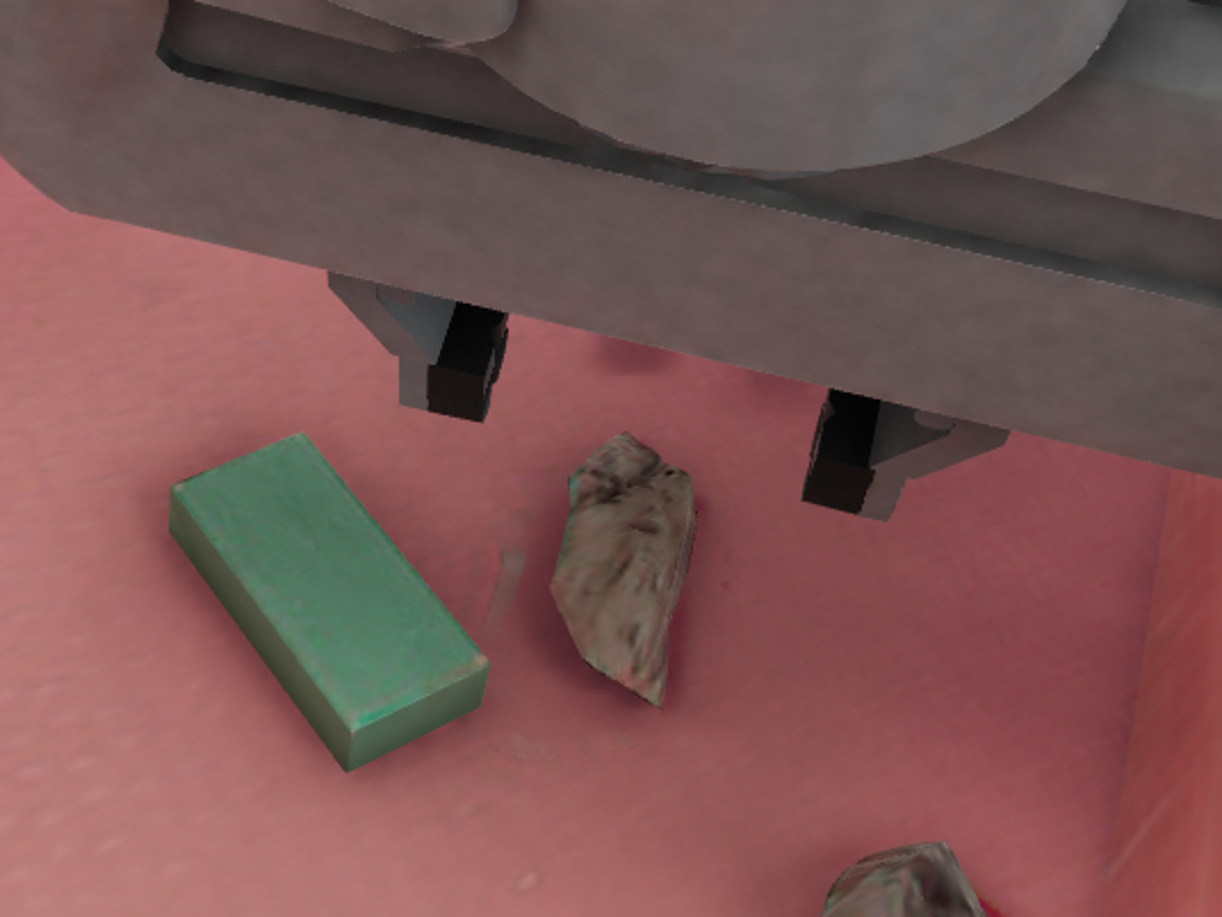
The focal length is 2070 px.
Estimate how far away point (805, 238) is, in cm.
26.6
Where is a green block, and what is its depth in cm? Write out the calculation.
Pixel: (286, 521)
Opposite edges: (254, 647), (394, 545)
Span in pixels = √((394 − 254)² + (647 − 545)²) = 173 px
Physical span ≈ 3.1 cm
Depth = focal length × physical span ÷ span in pixels = 2070 × 3.1 ÷ 173 = 37.1 cm
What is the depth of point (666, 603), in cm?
37.6
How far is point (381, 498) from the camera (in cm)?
39.5
